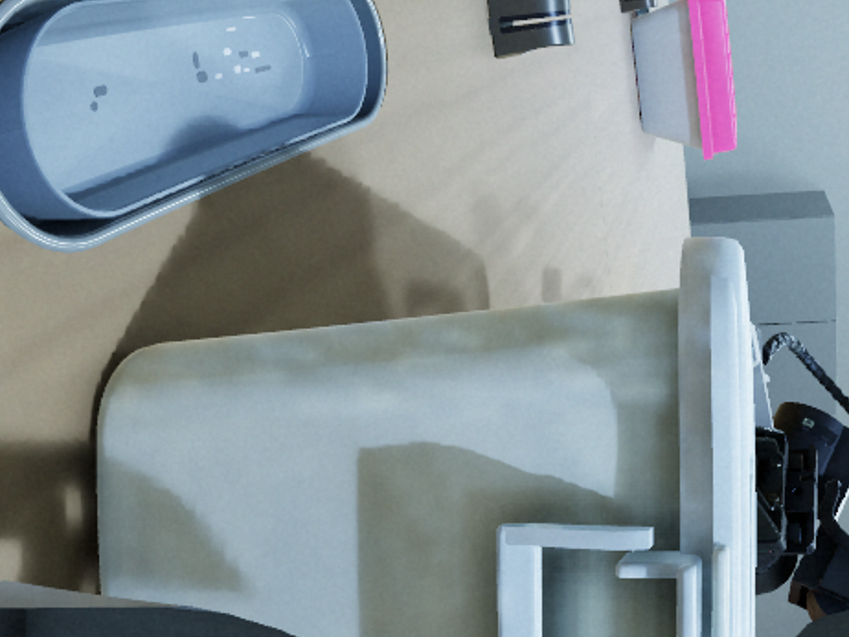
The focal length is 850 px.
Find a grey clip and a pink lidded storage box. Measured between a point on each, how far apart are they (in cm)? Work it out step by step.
Grey clip: pixel (506, 2), depth ≈ 50.1 cm
Pink lidded storage box: pixel (702, 105), depth ≈ 114.6 cm
Difference across the image ≈ 25.2 cm
Depth difference = 114.6 - 50.1 = 64.5 cm
Distance = sqrt(difference across the image^2 + depth difference^2) = sqrt(25.2^2 + 64.5^2) = 69.2 cm
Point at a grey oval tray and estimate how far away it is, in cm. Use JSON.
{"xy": [260, 68], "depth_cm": 30.7}
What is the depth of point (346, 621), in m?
0.147
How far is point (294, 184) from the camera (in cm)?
28.0
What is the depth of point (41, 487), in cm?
16.0
